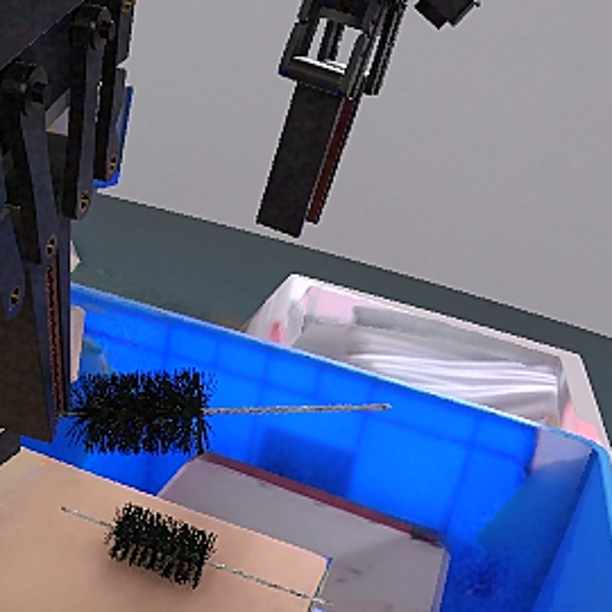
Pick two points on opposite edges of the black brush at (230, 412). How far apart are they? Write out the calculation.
Physical size ≈ 8.5 cm
Endpoints: (58, 412), (348, 412)
Apparent size = 348 − 58 = 290 px
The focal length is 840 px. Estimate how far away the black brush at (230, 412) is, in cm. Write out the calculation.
Distance = focal length × physical size / apparent size = 840 × 8.5 / 290 = 24.6 cm
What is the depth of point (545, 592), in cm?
81.3
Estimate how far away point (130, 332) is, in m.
0.912
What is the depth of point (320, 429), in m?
0.877
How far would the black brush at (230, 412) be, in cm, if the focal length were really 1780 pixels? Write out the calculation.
Distance = focal length × physical size / apparent size = 1780 × 8.5 / 290 = 52.2 cm
